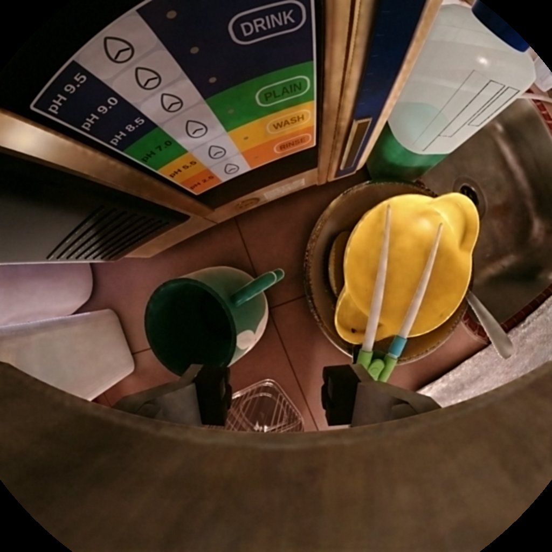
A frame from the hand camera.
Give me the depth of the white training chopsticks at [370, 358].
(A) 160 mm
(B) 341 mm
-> (A)
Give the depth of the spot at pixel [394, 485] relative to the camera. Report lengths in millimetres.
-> 20 mm
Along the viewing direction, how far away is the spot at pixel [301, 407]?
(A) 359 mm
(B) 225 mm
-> (B)
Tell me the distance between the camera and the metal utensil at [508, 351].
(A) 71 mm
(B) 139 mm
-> (B)
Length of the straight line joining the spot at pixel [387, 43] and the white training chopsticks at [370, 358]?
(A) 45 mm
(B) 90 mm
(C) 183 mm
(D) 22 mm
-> (C)
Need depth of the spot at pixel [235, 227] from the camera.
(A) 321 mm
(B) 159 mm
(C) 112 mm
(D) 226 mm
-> (D)
